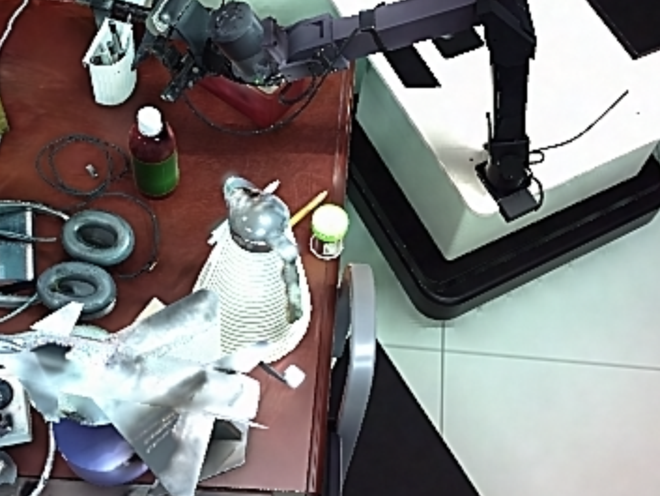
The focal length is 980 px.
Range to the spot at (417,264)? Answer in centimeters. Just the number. 202
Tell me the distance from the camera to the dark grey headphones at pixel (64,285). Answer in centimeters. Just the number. 133
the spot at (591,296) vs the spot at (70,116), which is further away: spot at (591,296)
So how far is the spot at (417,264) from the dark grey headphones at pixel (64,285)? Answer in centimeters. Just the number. 87
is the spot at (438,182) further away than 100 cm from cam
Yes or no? yes
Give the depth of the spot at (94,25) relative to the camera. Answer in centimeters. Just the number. 158
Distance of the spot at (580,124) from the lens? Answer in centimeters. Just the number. 160
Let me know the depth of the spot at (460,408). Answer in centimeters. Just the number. 207
